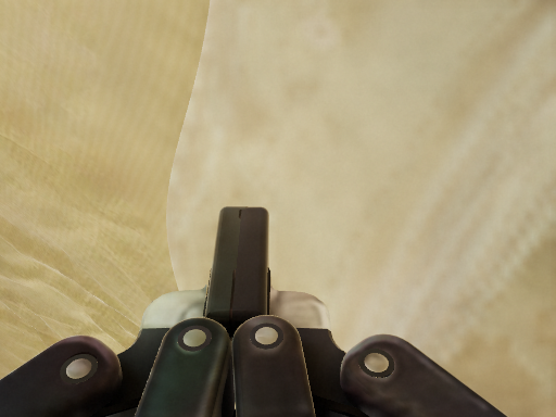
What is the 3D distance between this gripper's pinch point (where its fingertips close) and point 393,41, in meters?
0.064

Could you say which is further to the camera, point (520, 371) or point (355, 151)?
point (355, 151)

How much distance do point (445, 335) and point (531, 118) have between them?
5.7 centimetres

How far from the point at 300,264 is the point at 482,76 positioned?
4.24 inches

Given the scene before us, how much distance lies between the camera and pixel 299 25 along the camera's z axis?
0.168 meters

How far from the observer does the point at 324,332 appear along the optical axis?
4.09 inches

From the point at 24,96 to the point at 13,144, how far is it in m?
0.079

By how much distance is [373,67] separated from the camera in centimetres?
15.4

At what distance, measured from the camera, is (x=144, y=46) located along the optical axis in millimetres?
367

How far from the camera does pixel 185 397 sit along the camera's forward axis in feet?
0.281

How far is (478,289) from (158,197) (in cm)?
35.3

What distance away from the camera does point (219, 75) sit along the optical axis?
22.2 centimetres

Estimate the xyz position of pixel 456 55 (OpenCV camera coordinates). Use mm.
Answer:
(43, -37, 135)

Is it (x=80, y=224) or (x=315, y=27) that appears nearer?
(x=315, y=27)

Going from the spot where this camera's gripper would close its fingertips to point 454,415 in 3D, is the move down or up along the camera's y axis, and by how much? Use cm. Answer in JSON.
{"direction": "down", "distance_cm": 2.3}

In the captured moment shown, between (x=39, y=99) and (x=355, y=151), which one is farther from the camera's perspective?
(x=39, y=99)

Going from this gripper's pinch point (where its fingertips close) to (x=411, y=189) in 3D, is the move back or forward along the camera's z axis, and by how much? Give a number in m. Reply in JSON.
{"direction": "forward", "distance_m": 0.021}

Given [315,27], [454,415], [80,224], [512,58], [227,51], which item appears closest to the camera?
[454,415]

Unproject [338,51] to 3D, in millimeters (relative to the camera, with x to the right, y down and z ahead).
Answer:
(17, -45, 161)

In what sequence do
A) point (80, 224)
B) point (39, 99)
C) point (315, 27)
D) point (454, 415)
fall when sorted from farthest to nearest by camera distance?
point (80, 224) → point (39, 99) → point (315, 27) → point (454, 415)

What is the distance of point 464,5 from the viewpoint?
0.423 feet

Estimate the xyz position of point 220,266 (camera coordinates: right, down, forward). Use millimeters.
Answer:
(-12, 12, 114)

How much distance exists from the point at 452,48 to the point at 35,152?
48.0 centimetres

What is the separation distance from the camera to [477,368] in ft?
0.445

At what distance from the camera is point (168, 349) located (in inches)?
3.68

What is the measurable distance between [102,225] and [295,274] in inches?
13.95

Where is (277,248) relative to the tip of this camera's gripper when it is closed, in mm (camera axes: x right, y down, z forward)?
(8, 8, 82)
